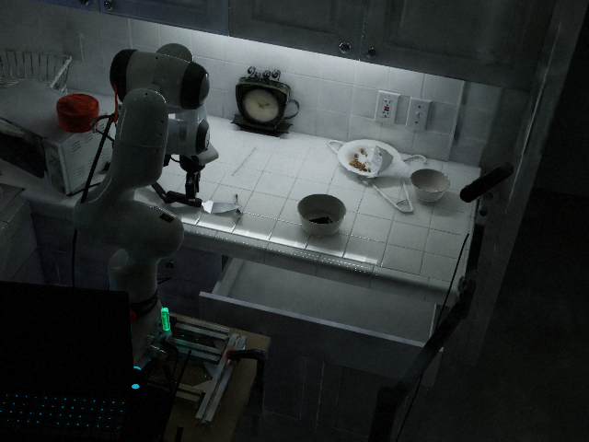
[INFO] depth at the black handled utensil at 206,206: 2.37 m
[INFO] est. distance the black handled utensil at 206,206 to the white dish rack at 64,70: 0.78 m
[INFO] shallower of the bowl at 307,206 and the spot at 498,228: the bowl at 307,206
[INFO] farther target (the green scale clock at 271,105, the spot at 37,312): the green scale clock at 271,105
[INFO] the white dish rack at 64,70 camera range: 2.71 m
